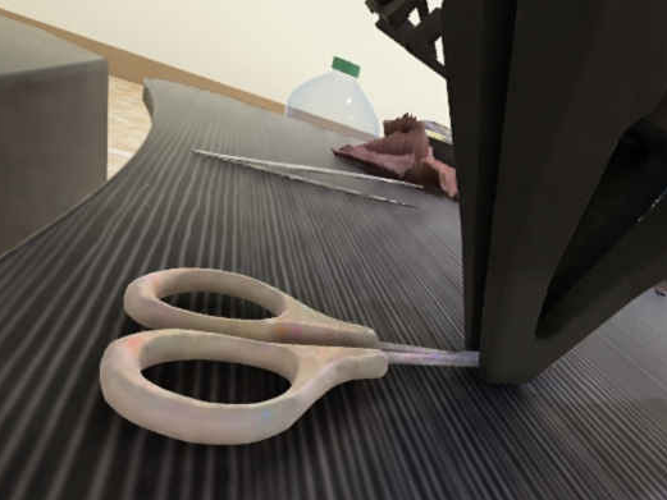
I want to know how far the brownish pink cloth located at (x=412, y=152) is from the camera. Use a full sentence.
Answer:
The z-distance from the camera to the brownish pink cloth located at (x=412, y=152) is 35.5 cm.
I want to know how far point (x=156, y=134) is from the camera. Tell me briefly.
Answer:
The z-distance from the camera to point (x=156, y=134) is 23.0 cm.
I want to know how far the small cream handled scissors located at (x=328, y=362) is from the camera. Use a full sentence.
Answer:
The z-distance from the camera to the small cream handled scissors located at (x=328, y=362) is 7.3 cm.
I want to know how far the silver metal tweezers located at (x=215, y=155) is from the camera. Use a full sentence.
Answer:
The z-distance from the camera to the silver metal tweezers located at (x=215, y=155) is 21.7 cm.
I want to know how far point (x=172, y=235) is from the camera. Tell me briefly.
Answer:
The z-distance from the camera to point (x=172, y=235) is 12.7 cm.
